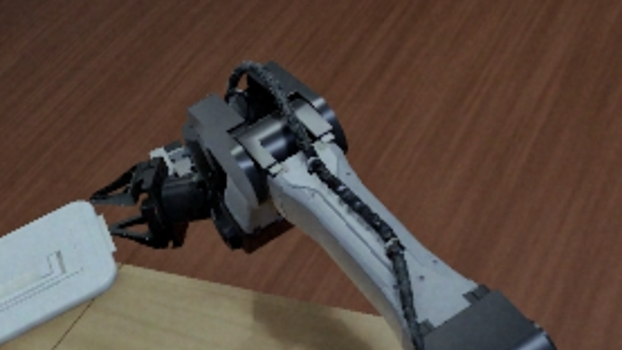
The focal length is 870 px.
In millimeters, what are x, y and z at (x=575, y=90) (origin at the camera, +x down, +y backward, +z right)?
(-203, -2169, 641)

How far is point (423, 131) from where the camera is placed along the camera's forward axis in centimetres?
221.6

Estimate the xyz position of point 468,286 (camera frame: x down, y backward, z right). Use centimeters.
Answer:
(7.5, -58.8, 10.5)

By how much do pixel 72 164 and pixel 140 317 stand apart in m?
1.77

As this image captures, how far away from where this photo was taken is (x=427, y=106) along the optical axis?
2294 mm

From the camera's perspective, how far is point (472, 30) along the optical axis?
252.5cm

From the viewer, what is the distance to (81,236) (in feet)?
3.37

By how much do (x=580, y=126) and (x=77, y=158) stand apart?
1.44 m

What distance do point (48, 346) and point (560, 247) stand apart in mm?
1174

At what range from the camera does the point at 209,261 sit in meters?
2.05

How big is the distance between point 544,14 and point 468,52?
24.5cm

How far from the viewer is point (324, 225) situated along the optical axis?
648mm

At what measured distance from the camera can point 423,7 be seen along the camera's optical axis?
106.66 inches

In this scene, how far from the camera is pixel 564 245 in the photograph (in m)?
1.78

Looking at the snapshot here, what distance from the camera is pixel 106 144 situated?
2616mm

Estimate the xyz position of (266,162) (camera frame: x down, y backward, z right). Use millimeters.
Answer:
(-9, -684, -36)
